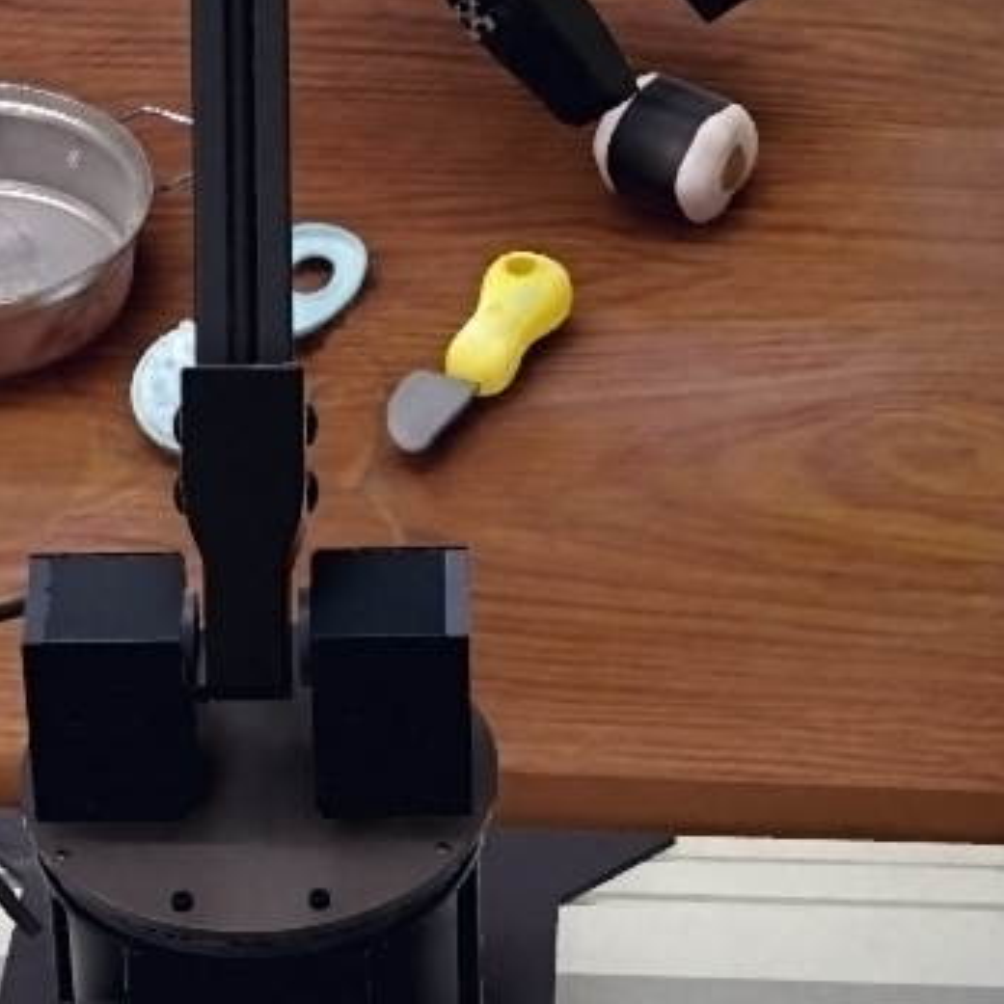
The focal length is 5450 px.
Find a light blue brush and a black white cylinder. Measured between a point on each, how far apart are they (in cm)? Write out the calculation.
Light blue brush: pixel (322, 311), depth ≈ 145.0 cm
Black white cylinder: pixel (710, 154), depth ≈ 146.5 cm
Difference across the image ≈ 11.3 cm
Depth difference = 146.5 − 145.0 = 1.5 cm
Straight-line distance = √(difference across the image² + depth difference²) = √(11.3² + 1.5²) = 11.4 cm
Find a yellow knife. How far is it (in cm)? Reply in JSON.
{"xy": [525, 282], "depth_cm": 143.2}
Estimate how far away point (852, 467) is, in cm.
140.0
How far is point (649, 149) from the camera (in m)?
1.467
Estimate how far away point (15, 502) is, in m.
1.397
